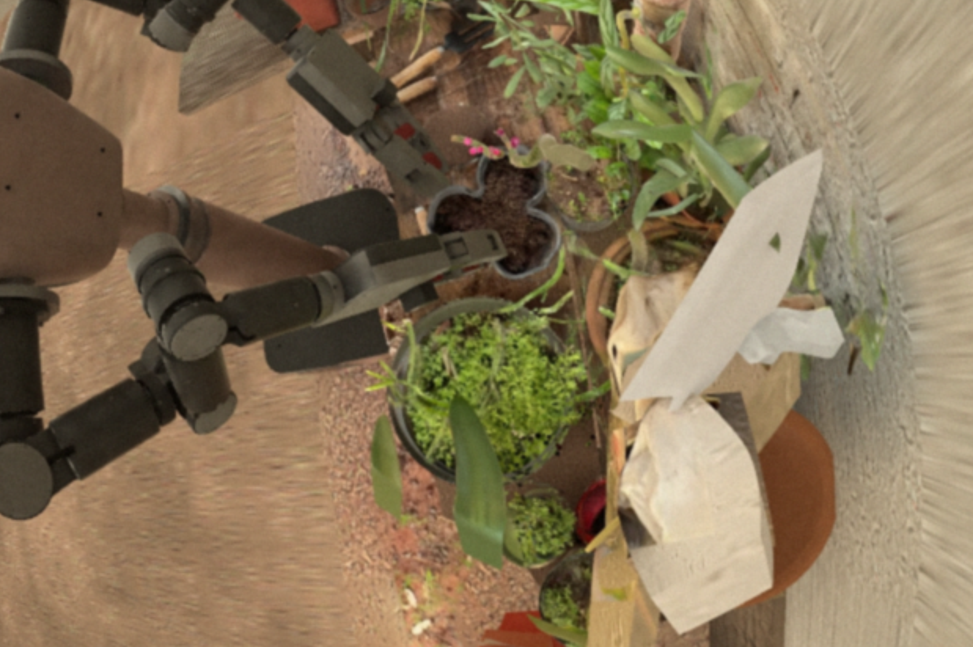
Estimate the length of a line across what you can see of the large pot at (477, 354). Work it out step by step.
Physical size ≈ 26.6 cm
Edge pixels: (457, 300), (531, 474)
Size in pixels = √((531 - 457)² + (474 - 300)²) = 189 px
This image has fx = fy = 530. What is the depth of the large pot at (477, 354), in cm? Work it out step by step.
Depth = focal length × physical size / size in pixels = 530 × 26.6 / 189 = 74.6 cm
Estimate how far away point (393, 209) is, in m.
1.429
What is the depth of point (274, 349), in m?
1.527
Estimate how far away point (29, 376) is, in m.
0.519
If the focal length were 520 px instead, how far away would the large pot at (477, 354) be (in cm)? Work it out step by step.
Depth = focal length × physical size / size in pixels = 520 × 26.6 / 189 = 73.2 cm
